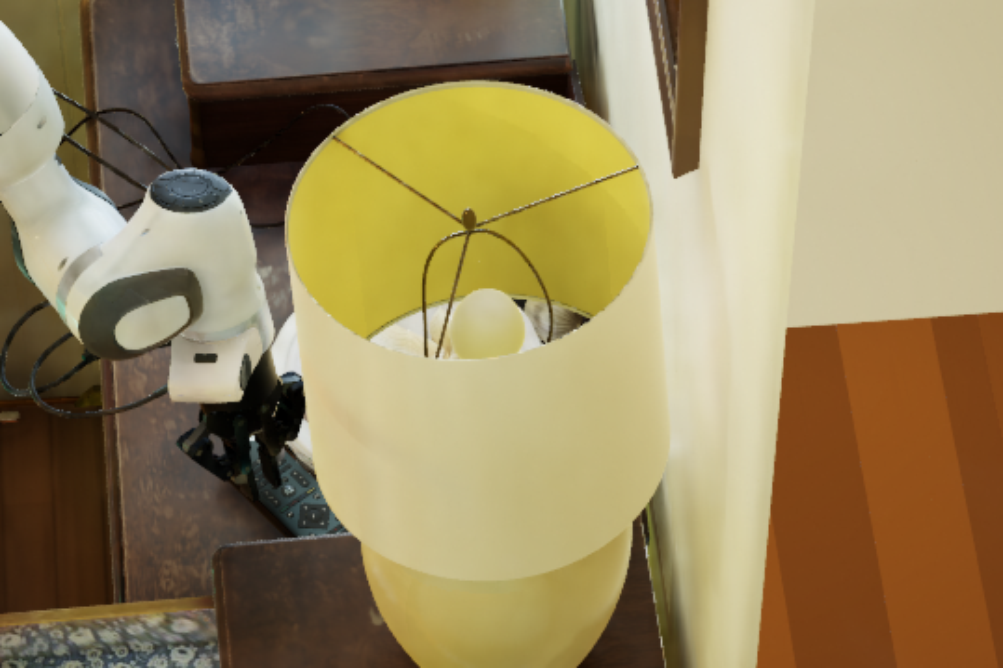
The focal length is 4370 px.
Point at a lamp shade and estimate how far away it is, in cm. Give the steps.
Pixel: (551, 494)
Endpoints: (457, 81), (498, 580)
Size in the image = √((498 − 457)² + (580 − 81)²) = 501 px
Actual size ≈ 39.3 cm
Distance from the camera = focal length × actual size ÷ size in the image = 4370 × 39.3 ÷ 501 = 342.8 cm
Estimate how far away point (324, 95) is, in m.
4.189
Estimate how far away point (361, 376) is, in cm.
329.8
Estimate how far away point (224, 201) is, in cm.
373.3
